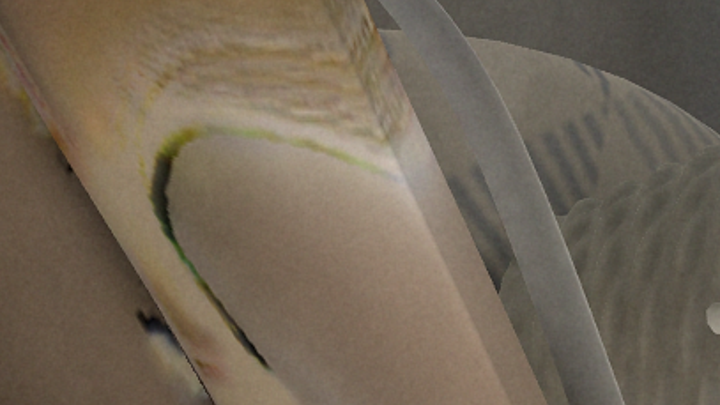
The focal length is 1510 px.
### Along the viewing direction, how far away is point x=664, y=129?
0.353 meters.

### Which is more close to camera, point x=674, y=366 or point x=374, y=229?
Point x=374, y=229.

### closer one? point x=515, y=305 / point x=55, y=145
Point x=55, y=145.

